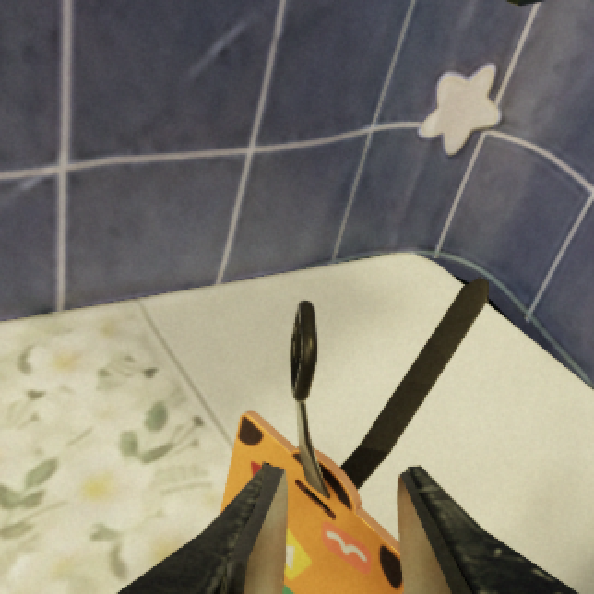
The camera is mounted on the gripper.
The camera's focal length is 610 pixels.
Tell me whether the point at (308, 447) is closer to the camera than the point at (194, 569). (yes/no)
no
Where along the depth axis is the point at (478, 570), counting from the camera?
In camera coordinates, the point at (478, 570) has a depth of 2.8 in.
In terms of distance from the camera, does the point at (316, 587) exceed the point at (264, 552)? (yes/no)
yes
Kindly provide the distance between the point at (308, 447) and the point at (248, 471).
From the point at (308, 447) to the point at (248, 471) it is 2.2 in.
